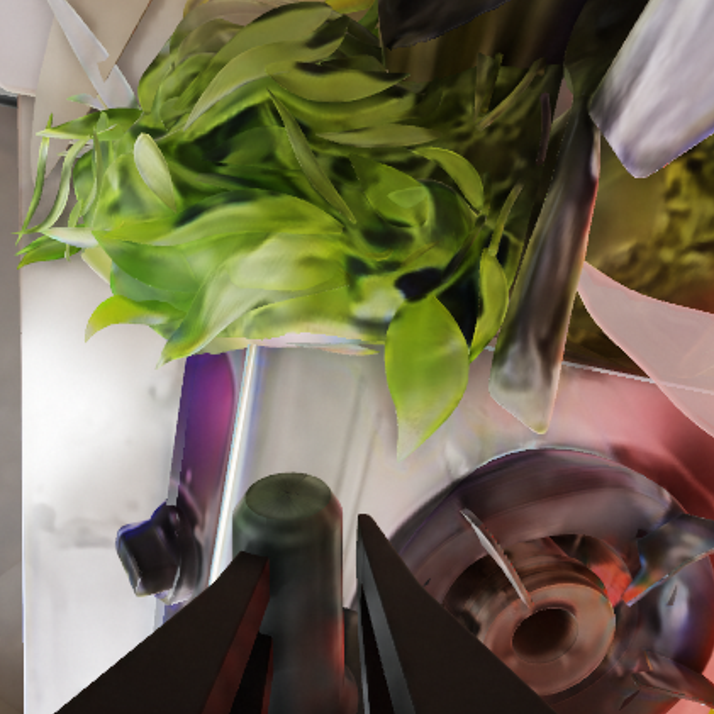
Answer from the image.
**If you measured straight from the green leaf at pixel (217,292) to the point at (553,438) with a ruler, what would you get? In mm, please.**
About 173 mm.

**If you measured straight from the point at (518,295) to the point at (711,256) with a ruler, what would you get? In mm, please.**
About 132 mm.

**If you measured straight from the point at (362,200) to the point at (346,567) with a ruler, what would you get? In mm, please.**
About 175 mm.

